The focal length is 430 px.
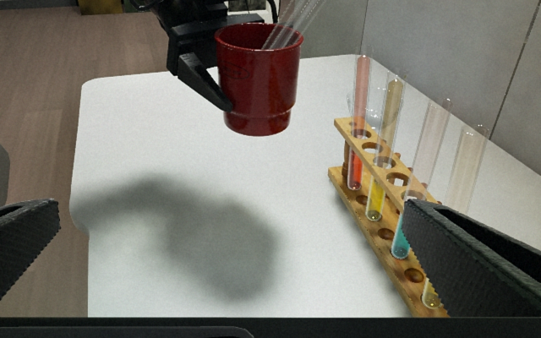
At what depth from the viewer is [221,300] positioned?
1.284ft

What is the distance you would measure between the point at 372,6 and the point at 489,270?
909 millimetres

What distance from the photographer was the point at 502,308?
0.070 metres

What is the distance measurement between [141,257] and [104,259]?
0.119 feet

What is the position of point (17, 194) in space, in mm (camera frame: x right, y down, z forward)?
(-1012, 103, 1705)

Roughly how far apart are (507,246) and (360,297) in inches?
13.00

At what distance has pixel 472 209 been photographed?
50.8cm

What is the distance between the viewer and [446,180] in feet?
1.825

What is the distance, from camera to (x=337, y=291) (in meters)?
0.403

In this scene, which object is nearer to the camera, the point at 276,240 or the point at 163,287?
the point at 163,287

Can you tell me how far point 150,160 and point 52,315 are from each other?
3.060ft

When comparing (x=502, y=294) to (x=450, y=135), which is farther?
(x=450, y=135)

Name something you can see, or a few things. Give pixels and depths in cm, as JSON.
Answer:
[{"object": "test tube", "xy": [462, 185], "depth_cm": 30.2}, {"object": "dark red cup", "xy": [258, 89], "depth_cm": 37.8}]

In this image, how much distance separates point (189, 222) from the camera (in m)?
0.477

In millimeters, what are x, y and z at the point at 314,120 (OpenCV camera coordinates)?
(70, -78, 684)

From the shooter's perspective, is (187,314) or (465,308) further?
(187,314)

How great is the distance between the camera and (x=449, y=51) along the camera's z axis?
2.321 ft

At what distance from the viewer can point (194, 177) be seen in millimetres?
549
